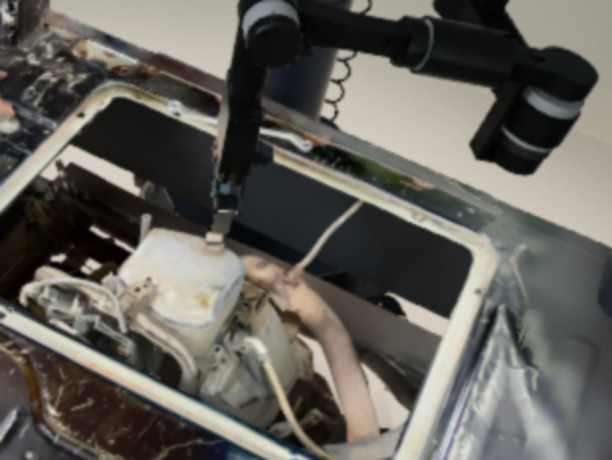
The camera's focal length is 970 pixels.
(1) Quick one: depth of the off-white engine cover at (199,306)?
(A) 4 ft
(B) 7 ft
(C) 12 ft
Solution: (A)
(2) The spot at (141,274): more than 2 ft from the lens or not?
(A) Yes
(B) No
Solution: (A)
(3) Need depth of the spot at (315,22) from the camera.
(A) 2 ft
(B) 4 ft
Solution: (B)
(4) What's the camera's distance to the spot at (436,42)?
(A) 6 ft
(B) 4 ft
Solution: (B)
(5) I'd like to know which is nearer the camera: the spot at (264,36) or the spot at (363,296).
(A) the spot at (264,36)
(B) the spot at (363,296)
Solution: (A)
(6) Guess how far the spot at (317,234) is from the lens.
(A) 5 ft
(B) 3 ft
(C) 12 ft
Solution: (A)
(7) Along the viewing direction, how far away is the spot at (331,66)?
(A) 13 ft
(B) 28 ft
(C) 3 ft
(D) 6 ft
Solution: (D)
